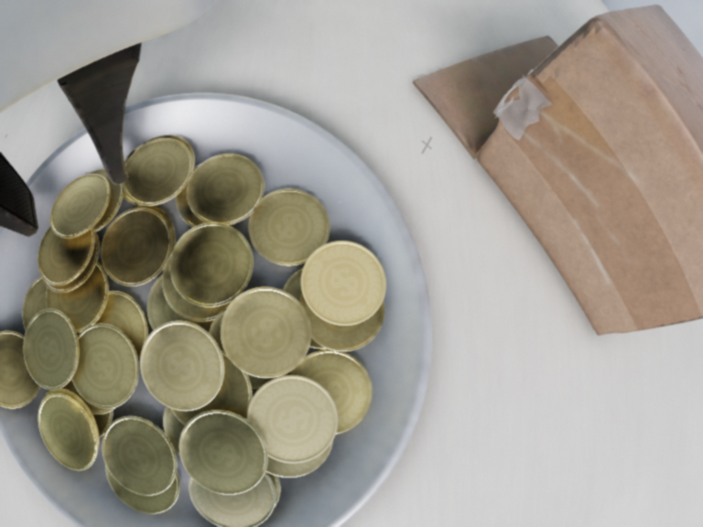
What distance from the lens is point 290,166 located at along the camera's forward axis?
0.15 m

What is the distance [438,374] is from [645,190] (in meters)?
0.12

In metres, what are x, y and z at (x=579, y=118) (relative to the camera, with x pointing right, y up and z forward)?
(0.092, 0.059, 0.111)

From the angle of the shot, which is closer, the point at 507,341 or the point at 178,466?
the point at 178,466

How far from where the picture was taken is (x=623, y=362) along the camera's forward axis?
0.17 meters

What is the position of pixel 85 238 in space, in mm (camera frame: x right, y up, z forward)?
(-112, 11, 116)

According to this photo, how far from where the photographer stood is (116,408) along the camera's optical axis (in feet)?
0.36

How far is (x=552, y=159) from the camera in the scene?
0.13 meters

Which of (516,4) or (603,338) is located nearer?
(603,338)

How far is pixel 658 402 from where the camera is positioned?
16.6 cm

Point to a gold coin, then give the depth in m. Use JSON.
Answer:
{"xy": [77, 202], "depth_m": 0.119}

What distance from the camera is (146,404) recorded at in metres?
0.11

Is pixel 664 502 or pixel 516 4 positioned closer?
pixel 664 502

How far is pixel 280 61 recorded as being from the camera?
169 millimetres

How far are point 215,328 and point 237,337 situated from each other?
0.01 m

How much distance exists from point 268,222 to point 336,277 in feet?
0.12

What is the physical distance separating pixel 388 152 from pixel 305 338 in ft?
0.32

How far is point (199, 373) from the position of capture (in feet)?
0.38

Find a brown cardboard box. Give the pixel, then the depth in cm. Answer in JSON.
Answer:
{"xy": [606, 165], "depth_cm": 11.2}
